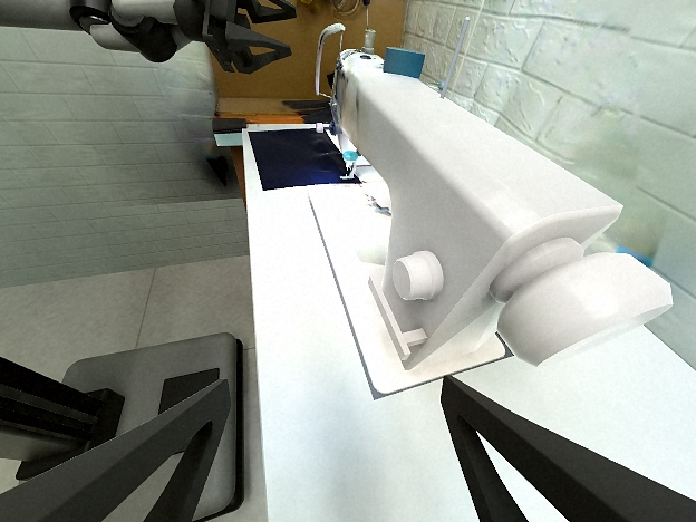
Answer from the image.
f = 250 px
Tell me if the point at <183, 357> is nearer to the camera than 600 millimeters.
nope
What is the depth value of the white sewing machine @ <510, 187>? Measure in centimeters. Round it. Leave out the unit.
15
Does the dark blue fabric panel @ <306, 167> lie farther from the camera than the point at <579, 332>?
yep
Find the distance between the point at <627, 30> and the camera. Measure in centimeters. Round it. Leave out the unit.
35
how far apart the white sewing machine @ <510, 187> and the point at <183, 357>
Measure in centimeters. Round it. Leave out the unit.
97
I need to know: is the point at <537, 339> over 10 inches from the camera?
nope
